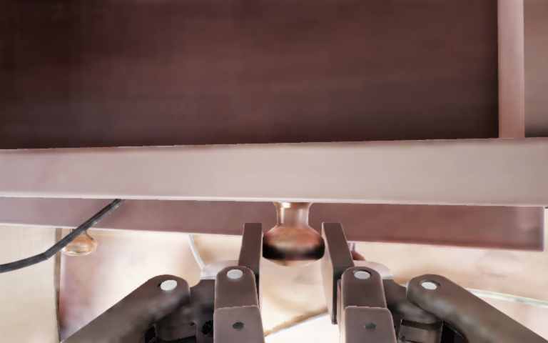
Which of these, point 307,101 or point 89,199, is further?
point 89,199

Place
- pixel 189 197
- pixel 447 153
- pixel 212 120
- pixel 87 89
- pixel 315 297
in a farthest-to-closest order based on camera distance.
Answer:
pixel 315 297 → pixel 87 89 → pixel 212 120 → pixel 189 197 → pixel 447 153

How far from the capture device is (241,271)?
0.494 feet

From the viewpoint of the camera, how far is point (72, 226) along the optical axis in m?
0.284

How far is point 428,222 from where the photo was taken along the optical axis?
220mm

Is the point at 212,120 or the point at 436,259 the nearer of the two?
the point at 212,120

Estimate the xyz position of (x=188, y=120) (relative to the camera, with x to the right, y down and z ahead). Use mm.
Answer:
(-43, -25, 249)

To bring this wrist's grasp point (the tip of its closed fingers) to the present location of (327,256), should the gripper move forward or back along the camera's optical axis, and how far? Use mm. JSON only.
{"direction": "back", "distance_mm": 23}

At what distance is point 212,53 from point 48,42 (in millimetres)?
103

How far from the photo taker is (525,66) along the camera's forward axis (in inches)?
5.11

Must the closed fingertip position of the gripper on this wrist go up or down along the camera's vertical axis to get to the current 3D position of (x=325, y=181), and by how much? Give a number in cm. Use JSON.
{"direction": "up", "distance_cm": 2.7}

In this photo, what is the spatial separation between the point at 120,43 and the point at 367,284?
19.0 centimetres

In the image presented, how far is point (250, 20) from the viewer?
239 millimetres

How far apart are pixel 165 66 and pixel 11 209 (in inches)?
5.31

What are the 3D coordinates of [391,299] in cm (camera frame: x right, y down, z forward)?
(3.4, 3.7, 14.5)

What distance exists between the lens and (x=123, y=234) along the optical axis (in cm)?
90.5

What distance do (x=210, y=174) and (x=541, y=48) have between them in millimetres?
93

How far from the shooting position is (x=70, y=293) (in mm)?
939

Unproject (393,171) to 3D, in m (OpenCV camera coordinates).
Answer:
(0.030, 0.000, 0.125)

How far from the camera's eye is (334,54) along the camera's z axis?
0.225 m

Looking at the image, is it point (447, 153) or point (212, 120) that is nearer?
point (447, 153)

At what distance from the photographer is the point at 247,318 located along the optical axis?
0.399 ft

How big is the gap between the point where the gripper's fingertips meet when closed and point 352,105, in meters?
0.070

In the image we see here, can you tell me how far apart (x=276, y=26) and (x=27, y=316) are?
765 millimetres

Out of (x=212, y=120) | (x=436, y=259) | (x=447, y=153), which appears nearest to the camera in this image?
(x=447, y=153)

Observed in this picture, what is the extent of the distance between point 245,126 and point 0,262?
0.690 m

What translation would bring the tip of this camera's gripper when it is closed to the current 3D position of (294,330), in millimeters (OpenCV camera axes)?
(25, 221, 593)
